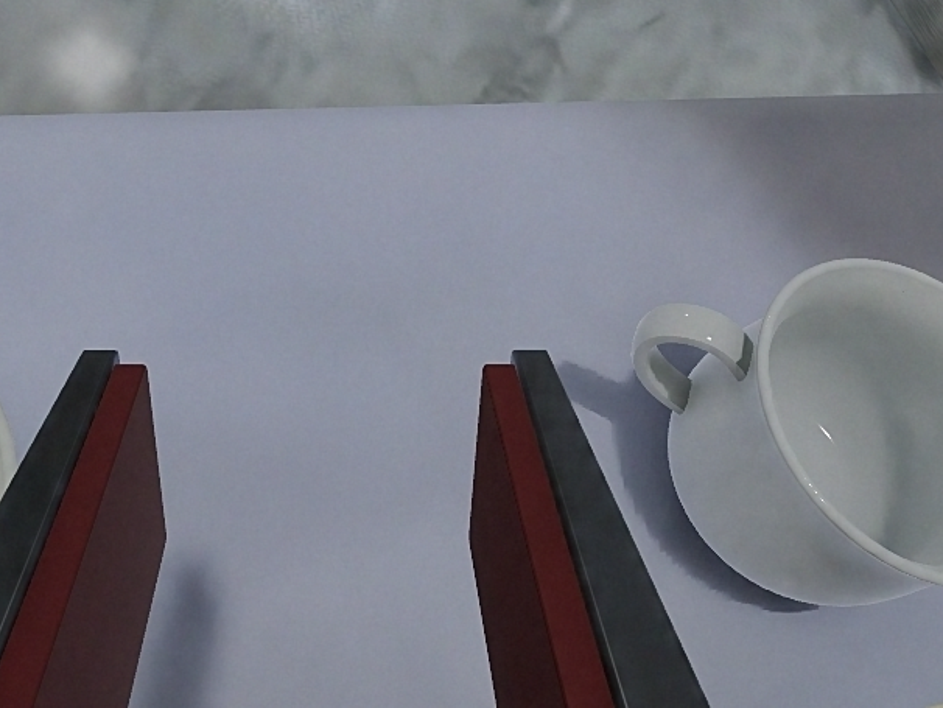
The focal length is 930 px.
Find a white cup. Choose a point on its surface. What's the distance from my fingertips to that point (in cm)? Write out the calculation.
Where the fingertips would meet: pixel (316, 453), depth ≈ 9.7 cm
White cup: pixel (875, 480), depth ≈ 28.2 cm
Ahead = object depth − fingertip depth = 28.2 − 9.7 = 18.5 cm
Right of the fingertips ≈ 16.4 cm
Down from the fingertips ≈ 4.6 cm
Straight-line distance = √(ahead² + right² + down²) = √(18.5² + 16.4² + 4.6²) = 25.1 cm
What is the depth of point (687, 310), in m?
0.239
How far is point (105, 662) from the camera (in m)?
0.075
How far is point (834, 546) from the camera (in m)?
0.222
